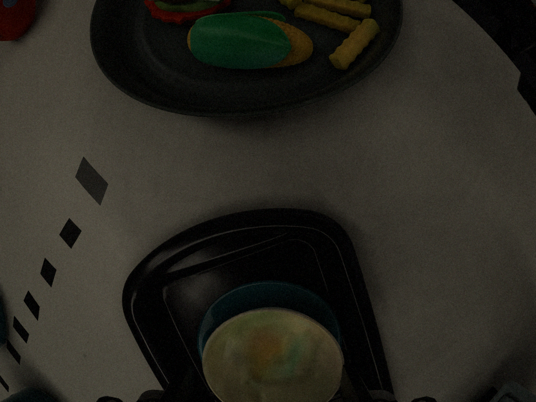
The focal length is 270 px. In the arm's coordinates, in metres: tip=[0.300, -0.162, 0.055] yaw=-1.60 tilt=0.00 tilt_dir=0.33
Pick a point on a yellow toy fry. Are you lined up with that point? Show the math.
Yellow toy fry: at (364, 29)
Where the gripper would land: (267, 351)
Offset right in the picture ≈ 0.071 m
Offset up in the picture ≈ 0.227 m
Picture right, in the arm's axes = (cos(yaw), sin(yaw)) = (cos(-1.60), sin(-1.60)) = (-0.029, -1.000)
Picture up, in the arm's axes = (-sin(yaw), cos(yaw)) = (1.000, -0.029)
Move = offset right · picture right + offset up · picture up = 0.071 · (-0.029, -1.000) + 0.227 · (1.000, -0.029) = (0.225, -0.078) m
Goal = tip + move = (0.300, -0.162) + (0.225, -0.078) = (0.525, -0.240) m
Length of the move = √(0.225² + (-0.078)²) = 0.238 m
Lined up (within 0.02 m)? 0.238 ≥ 0.02, so no
